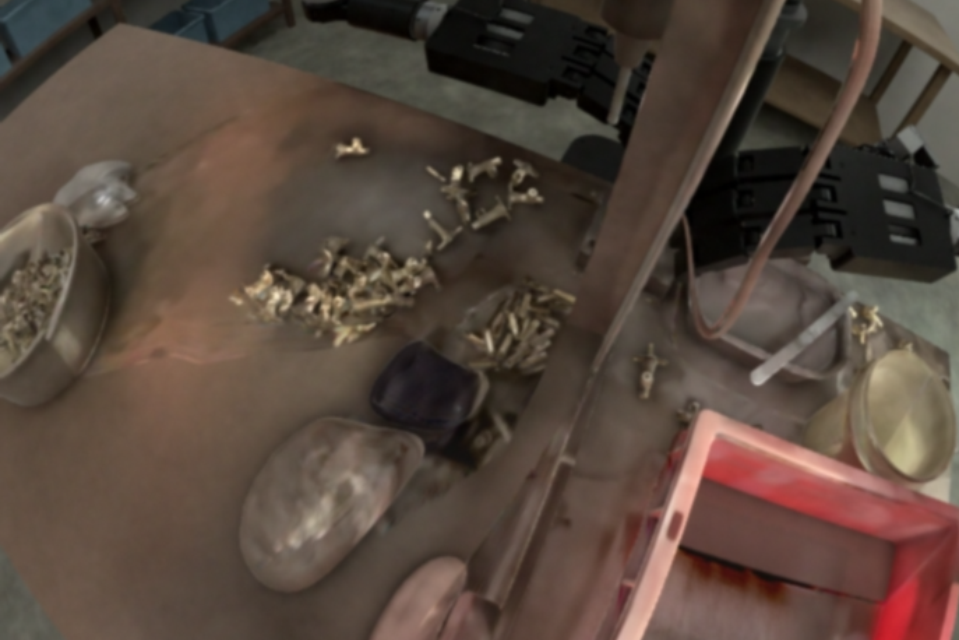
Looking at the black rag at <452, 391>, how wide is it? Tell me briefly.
Close to 3.4 inches.
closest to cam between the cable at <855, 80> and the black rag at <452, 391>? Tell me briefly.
That's the cable.
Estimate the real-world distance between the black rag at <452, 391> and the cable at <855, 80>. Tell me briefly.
About 14.6 inches.
